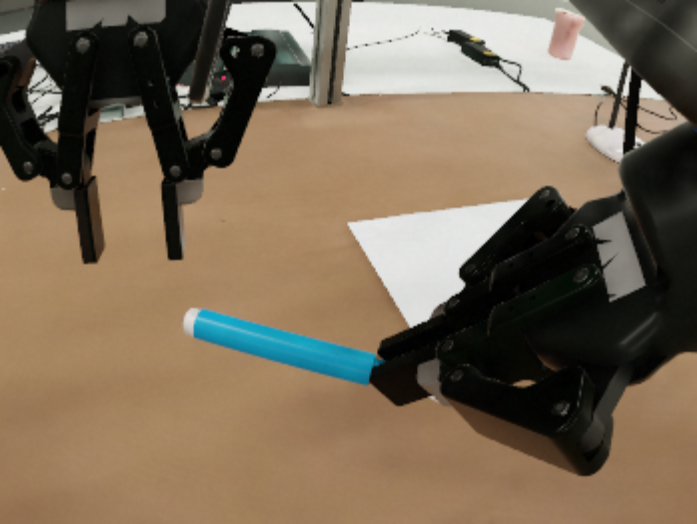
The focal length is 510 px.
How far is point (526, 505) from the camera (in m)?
0.319
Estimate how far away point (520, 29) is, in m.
1.482
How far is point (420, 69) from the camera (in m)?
0.991
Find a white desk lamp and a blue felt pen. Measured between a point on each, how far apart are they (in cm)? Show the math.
White desk lamp: pixel (606, 137), depth ~ 78.3 cm
Blue felt pen: pixel (288, 343), depth ~ 22.4 cm
Gap in the image plane ~ 55.6 cm
Depth gap = 78.3 - 22.4 = 55.9 cm
Distance = sqrt(gap in the image plane**2 + depth gap**2) = sqrt(55.6**2 + 55.9**2) = 78.8 cm
